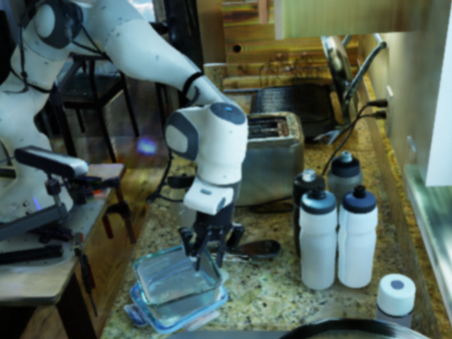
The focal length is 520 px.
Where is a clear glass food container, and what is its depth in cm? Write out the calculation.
Position in the image: (156, 272)
Endpoints: (140, 293), (217, 267)
Size in pixels = sqrt((217 - 140)^2 + (293 - 267)^2) = 81 px
True size: about 16.4 cm
Distance from the camera = focal length * true size / size in pixels = 520 * 16.4 / 81 = 105.3 cm
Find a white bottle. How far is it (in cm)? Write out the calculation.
Position in the image: (319, 249)
Endpoints: (300, 248), (335, 248)
Size in pixels = 335 - 300 = 35 px
True size: about 7.0 cm
Distance from the camera = focal length * true size / size in pixels = 520 * 7.0 / 35 = 104.0 cm
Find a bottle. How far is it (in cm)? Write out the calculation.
Position in the image: (358, 207)
Endpoints: (337, 235), (375, 237)
Size in pixels = sqrt((375 - 337)^2 + (237 - 235)^2) = 38 px
True size: about 7.4 cm
Distance from the camera = focal length * true size / size in pixels = 520 * 7.4 / 38 = 101.3 cm
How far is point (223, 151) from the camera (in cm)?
93.4
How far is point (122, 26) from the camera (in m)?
1.046
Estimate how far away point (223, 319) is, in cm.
105.5
